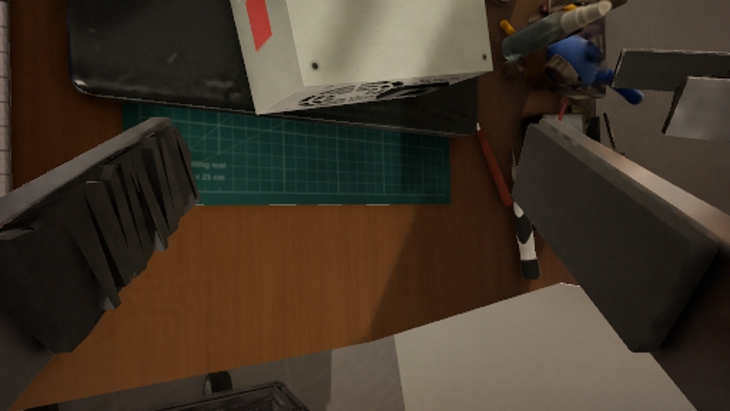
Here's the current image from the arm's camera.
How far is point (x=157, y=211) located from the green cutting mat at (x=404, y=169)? around 12.2 inches
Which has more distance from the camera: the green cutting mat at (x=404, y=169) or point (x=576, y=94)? point (x=576, y=94)
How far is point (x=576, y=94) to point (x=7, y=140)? around 24.1 inches
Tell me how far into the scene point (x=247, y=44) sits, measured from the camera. around 9.8 inches
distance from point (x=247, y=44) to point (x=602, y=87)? around 20.8 inches
